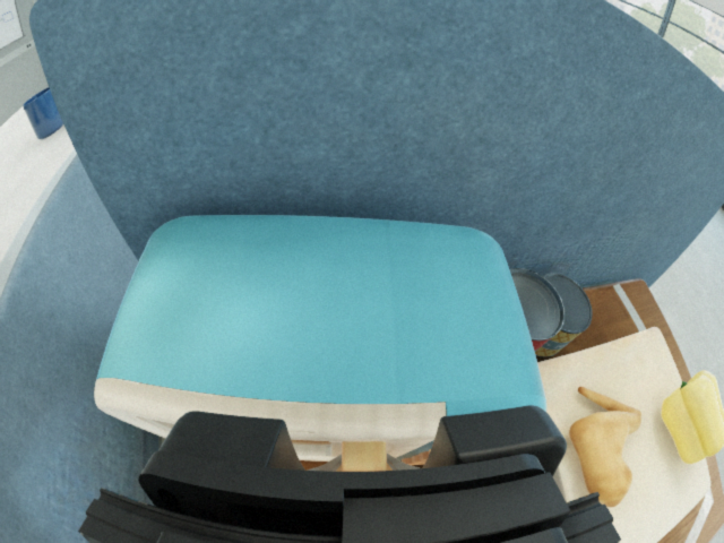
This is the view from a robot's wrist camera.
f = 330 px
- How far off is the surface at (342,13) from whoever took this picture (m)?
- 0.102 meters.
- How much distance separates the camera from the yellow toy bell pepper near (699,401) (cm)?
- 10.8 centimeters.
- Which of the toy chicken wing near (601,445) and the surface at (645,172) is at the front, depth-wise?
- The toy chicken wing near (601,445).
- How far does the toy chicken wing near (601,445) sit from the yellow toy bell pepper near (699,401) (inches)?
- 3.3 inches.
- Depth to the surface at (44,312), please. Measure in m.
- 0.155 meters.
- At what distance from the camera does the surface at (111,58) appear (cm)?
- 9.1 centimeters.
